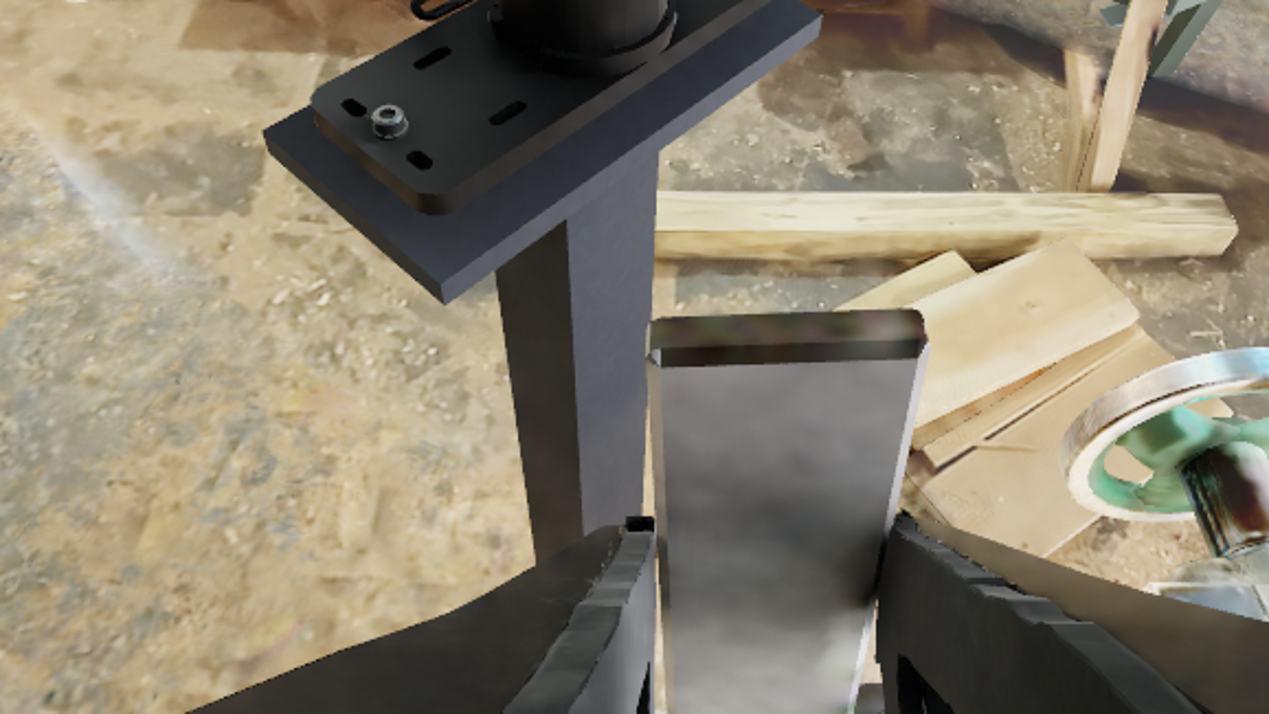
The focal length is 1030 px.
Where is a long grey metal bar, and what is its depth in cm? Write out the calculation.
Location: (756, 594)
Opposite edges: (656, 543), (888, 535)
Apparent size = sqrt((888 - 656)^2 + (543 - 535)^2) = 232 px
True size: about 2.0 cm
Depth = focal length * true size / apparent size = 1030 * 2.0 / 232 = 8.9 cm
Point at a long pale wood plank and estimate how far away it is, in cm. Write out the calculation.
Location: (1186, 218)
Opposite edges: (946, 193), (946, 252)
Apparent size = 252 - 193 = 59 px
True size: about 9.1 cm
Depth = focal length * true size / apparent size = 1030 * 9.1 / 59 = 158.9 cm
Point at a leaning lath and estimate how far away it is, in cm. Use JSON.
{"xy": [1127, 56], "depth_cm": 157.0}
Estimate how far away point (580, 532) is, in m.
0.653
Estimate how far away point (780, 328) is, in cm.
7.5
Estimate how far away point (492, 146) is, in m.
0.339
